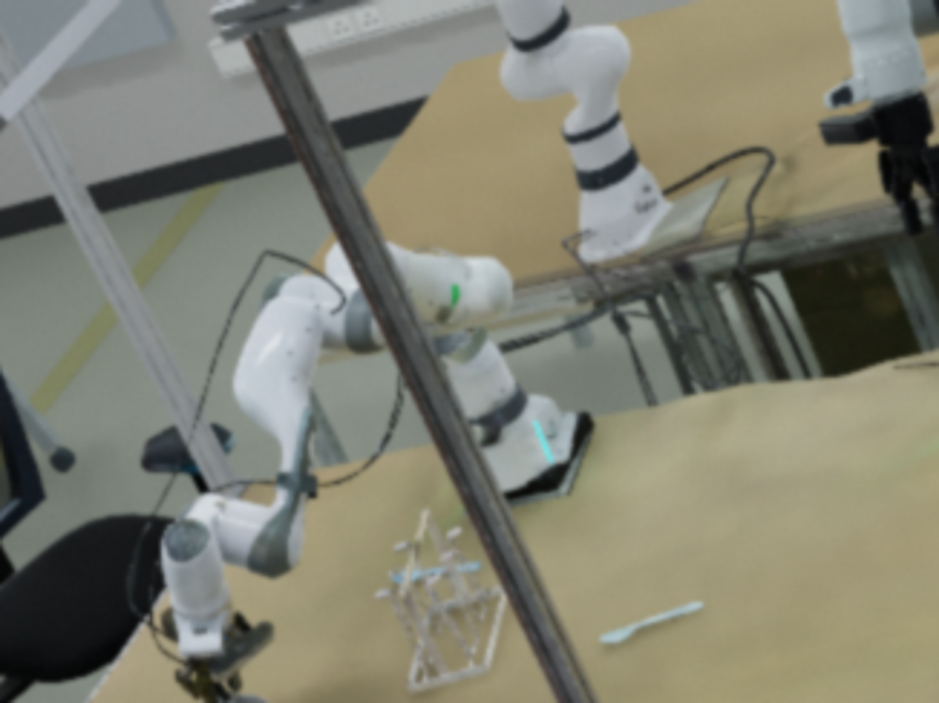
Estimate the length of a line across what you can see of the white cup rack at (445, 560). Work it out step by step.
Actual size ≈ 24.8 cm
Edges: (417, 530), (469, 676)
Size in the image = sqrt((469 - 417)^2 + (676 - 530)^2) = 155 px
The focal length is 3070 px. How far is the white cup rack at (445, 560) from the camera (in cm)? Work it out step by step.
Depth = focal length * actual size / size in the image = 3070 * 24.8 / 155 = 491.2 cm
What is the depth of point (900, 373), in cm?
491.1
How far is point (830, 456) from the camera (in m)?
4.77
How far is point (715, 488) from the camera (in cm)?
483.8
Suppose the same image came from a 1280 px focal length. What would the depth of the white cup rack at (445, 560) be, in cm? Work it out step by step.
Depth = focal length * actual size / size in the image = 1280 * 24.8 / 155 = 204.8 cm
